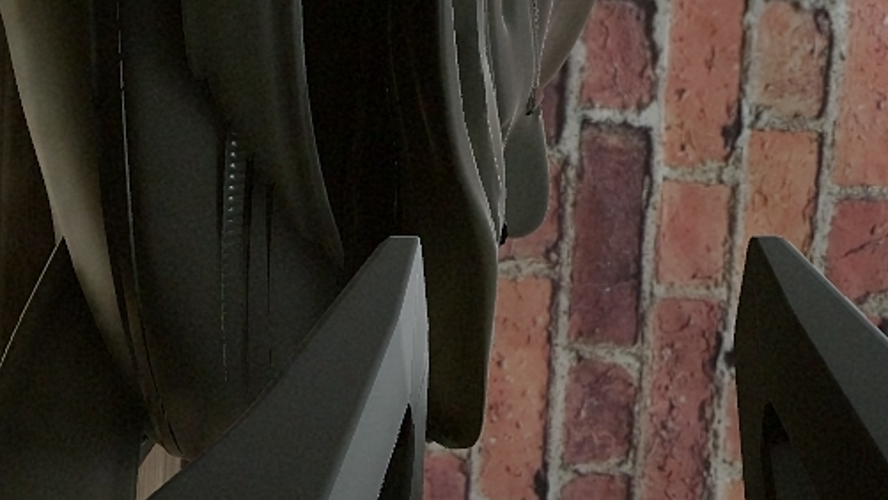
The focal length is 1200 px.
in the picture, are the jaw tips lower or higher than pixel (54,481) higher
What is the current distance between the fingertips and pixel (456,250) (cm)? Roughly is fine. 21 cm
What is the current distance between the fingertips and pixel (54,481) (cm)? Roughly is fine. 27 cm
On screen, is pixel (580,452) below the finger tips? yes
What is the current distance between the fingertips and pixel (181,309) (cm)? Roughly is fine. 20 cm
